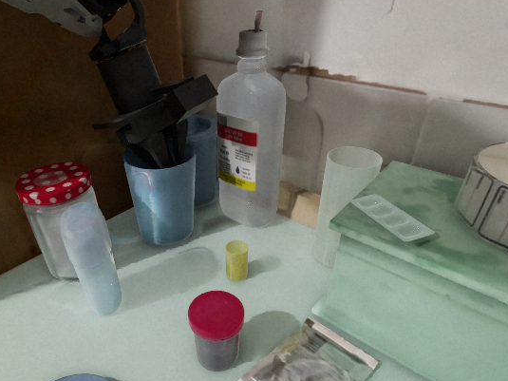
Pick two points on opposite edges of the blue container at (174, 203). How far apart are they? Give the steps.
Actual span ≈ 7.8 cm
Edge pixels: (132, 199), (194, 191)
Apparent span = √((194 − 132)² + (199 − 191)²) = 63 px
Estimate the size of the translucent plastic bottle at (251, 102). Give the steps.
Actual span ≈ 23.2 cm
Edge pixels: (251, 29), (251, 227)
Apparent span = 227 − 29 = 198 px
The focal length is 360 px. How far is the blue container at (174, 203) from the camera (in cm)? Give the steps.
Depth = focal length × actual span ÷ apparent span = 360 × 7.8 ÷ 63 = 44.6 cm
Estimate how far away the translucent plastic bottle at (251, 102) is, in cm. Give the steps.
Depth = focal length × actual span ÷ apparent span = 360 × 23.2 ÷ 198 = 42.2 cm
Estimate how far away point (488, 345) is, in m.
0.256
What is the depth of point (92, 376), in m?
0.313
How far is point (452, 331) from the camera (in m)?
0.271
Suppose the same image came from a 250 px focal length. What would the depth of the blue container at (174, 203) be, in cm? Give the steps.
Depth = focal length × actual span ÷ apparent span = 250 × 7.8 ÷ 63 = 31.0 cm
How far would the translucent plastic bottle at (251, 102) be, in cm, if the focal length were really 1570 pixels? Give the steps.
Depth = focal length × actual span ÷ apparent span = 1570 × 23.2 ÷ 198 = 184.0 cm
